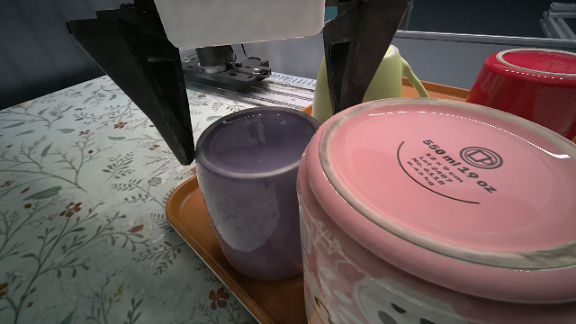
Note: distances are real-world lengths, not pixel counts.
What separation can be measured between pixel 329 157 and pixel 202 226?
163 mm

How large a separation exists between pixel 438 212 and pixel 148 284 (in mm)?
191

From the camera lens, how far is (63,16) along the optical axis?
0.49 metres

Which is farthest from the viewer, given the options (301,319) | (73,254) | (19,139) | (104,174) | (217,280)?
(19,139)

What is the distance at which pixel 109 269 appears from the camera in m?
0.18

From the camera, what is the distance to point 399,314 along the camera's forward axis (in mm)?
57

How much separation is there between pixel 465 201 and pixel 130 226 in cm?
24.3

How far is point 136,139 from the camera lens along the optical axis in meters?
0.33

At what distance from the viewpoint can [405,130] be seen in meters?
0.09

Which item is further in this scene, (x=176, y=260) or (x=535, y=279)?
(x=176, y=260)

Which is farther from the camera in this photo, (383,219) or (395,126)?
(395,126)

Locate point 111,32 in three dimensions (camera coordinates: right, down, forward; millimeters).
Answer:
(-70, -51, 98)

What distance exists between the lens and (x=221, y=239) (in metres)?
0.15

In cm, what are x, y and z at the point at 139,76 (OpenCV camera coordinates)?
(-6.6, -3.8, 11.0)

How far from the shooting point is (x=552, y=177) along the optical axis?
0.218ft

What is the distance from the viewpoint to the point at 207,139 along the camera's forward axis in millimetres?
147

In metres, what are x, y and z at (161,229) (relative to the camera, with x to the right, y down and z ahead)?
(-0.108, 0.057, 0.211)

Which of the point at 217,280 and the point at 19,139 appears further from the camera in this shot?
the point at 19,139

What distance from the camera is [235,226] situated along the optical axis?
0.13 m

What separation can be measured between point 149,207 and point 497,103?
0.32m

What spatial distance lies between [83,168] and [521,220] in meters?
0.37

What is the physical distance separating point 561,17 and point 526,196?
1.03 m

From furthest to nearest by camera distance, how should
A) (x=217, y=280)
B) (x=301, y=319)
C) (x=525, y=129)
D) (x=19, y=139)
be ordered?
(x=19, y=139) > (x=217, y=280) > (x=301, y=319) > (x=525, y=129)
